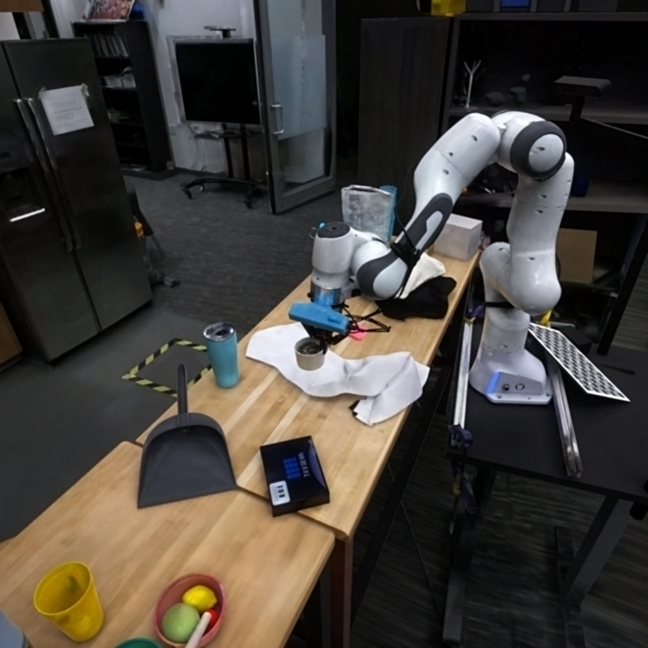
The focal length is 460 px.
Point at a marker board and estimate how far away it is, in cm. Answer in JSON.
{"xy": [585, 371], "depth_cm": 128.8}
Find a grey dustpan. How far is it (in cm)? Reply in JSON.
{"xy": [197, 457], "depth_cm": 113.8}
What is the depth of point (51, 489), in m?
2.258
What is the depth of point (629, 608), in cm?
178.0
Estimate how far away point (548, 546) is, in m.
1.992
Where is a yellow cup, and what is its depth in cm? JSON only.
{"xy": [57, 603], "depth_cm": 80.1}
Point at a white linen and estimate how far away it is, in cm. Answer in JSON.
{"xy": [385, 388], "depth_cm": 129.3}
